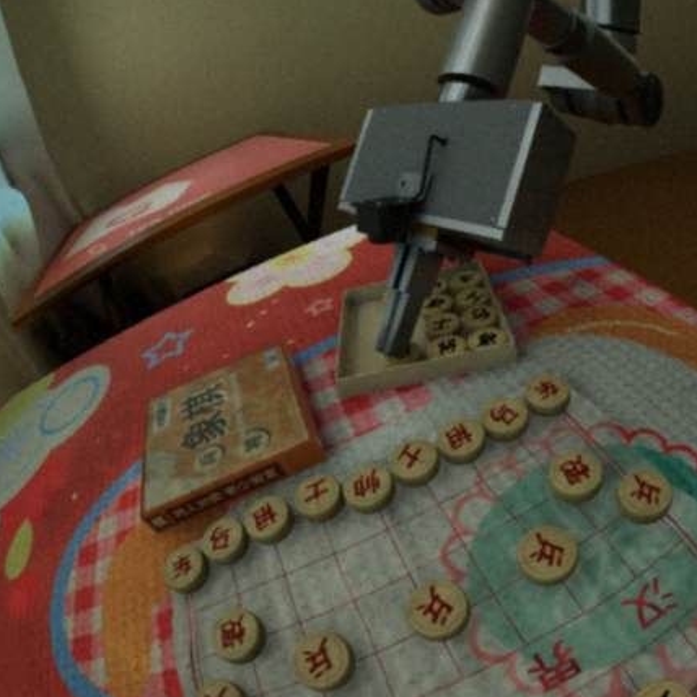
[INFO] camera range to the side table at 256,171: 1.047 metres.
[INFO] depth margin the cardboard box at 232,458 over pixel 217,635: 0.089 metres.
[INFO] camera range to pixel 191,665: 0.190 metres.
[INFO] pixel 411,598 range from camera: 0.181 metres.
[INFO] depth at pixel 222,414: 0.319 metres.
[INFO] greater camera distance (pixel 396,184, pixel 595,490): Pixel 396,184.
